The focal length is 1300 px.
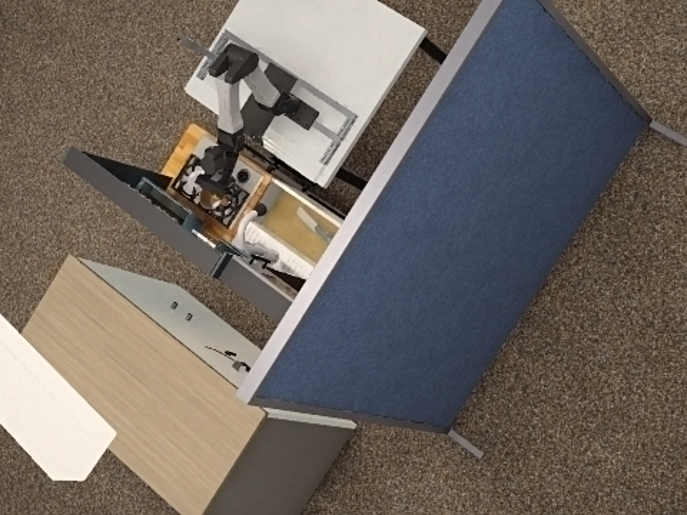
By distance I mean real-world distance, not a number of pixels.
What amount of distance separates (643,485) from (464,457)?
58.9 cm

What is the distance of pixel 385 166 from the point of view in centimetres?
308.5

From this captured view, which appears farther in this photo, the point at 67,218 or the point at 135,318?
the point at 67,218

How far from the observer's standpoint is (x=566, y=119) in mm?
3680

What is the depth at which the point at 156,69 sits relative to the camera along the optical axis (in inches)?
201.58

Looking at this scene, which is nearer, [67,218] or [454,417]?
[454,417]

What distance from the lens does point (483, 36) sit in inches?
120.12

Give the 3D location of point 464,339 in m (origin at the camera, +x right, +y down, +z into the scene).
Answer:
(0.369, 0.251, 3.986)

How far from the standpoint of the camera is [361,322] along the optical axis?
3383 mm

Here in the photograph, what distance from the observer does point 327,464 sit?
4413 millimetres

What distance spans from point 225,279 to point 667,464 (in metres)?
1.488

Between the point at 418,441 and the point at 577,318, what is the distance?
2.210 feet

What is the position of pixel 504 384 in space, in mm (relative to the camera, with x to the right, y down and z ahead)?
(526, 414, 4271)

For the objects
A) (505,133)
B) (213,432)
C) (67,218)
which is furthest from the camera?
(67,218)

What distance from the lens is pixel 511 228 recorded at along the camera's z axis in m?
3.801

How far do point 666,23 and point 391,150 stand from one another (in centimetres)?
157.0

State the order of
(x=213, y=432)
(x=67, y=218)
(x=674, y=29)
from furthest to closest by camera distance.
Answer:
(x=67, y=218) > (x=674, y=29) > (x=213, y=432)

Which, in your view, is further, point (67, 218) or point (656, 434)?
point (67, 218)

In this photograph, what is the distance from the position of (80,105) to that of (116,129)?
0.727 ft

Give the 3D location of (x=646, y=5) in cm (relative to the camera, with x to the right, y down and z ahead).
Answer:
(99.0, -82.6, 428.5)

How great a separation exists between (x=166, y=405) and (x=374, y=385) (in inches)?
28.63

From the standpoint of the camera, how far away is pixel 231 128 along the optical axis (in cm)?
387.4

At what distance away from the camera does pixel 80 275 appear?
13.903 ft
